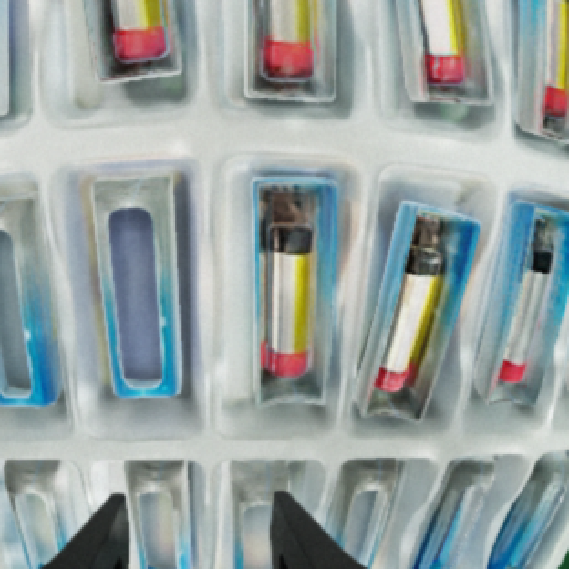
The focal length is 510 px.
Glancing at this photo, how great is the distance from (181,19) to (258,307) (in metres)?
0.100

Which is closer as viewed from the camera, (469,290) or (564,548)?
(469,290)

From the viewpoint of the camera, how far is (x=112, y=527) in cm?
8.4

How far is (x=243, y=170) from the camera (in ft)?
0.569

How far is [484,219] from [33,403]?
176 millimetres

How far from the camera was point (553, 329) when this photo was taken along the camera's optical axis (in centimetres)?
18.9

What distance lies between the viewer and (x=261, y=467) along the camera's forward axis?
0.672 feet

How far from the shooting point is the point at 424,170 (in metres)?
0.168

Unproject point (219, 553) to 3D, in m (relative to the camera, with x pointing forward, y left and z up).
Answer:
(0.225, 0.029, -0.131)

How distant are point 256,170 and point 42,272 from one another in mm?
81

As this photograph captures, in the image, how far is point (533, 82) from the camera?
0.536 ft

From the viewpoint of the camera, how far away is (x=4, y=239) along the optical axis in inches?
6.52

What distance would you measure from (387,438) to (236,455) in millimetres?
60

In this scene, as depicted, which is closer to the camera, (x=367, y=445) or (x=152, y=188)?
(x=152, y=188)

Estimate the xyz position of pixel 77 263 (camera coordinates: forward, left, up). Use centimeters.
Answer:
(16.6, 7.0, 0.9)

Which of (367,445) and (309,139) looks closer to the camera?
(309,139)

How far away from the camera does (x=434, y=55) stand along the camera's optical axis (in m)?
0.161

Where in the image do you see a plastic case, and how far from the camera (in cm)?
(128, 188), 15.1 cm
